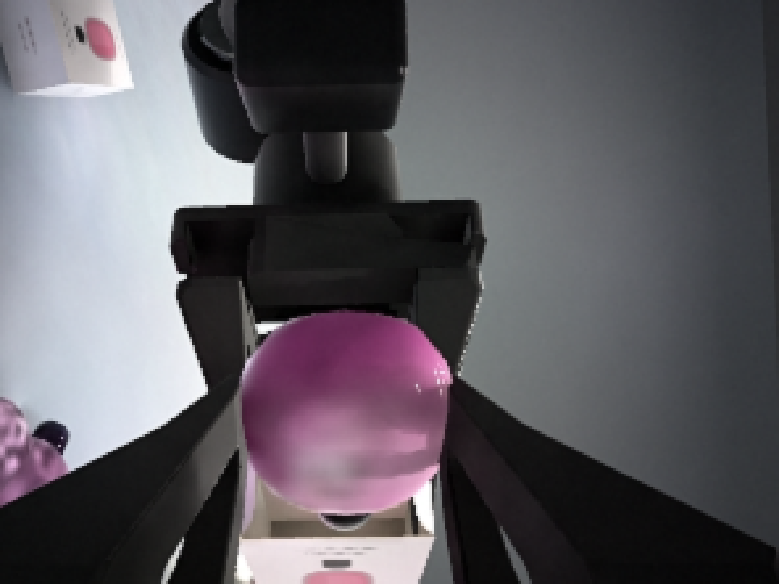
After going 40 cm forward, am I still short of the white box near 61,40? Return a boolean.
false

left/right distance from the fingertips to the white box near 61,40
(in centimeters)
left 12.7

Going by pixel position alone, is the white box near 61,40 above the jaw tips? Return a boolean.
true

